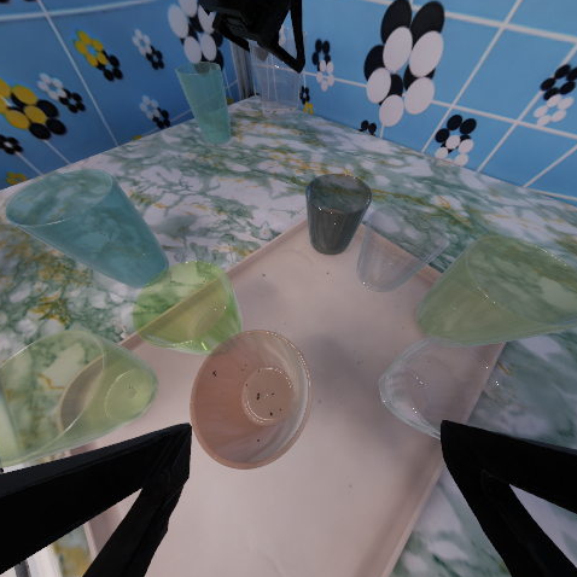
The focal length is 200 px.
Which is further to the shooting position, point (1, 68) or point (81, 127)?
point (81, 127)

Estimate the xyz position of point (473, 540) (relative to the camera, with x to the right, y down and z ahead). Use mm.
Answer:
(135, 179, 143)

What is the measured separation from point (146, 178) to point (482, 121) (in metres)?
0.64

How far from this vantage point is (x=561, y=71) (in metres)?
0.26

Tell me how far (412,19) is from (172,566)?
0.75m

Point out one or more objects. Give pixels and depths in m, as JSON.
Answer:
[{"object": "clear glass", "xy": [394, 258], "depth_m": 0.173}, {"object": "teal glass", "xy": [89, 227], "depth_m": 0.172}, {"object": "pinkish glass", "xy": [254, 413], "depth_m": 0.183}, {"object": "bright green glass", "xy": [162, 308], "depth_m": 0.183}, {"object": "pale green glass", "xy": [71, 385], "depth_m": 0.177}]

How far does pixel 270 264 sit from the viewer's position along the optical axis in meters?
0.27

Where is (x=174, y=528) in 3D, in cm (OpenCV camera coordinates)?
(-8.1, 17.2, 15.6)

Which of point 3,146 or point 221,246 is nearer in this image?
point 221,246

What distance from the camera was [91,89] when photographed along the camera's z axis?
0.43 metres

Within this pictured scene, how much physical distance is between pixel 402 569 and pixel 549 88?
61.4cm

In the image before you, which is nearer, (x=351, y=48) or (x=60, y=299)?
(x=60, y=299)

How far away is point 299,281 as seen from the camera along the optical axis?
252 mm

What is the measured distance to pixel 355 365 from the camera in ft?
0.66

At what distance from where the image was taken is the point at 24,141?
0.42 metres

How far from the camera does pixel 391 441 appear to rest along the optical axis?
17.1 cm

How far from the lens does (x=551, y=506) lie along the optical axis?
148 millimetres

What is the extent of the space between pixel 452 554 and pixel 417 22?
692 millimetres
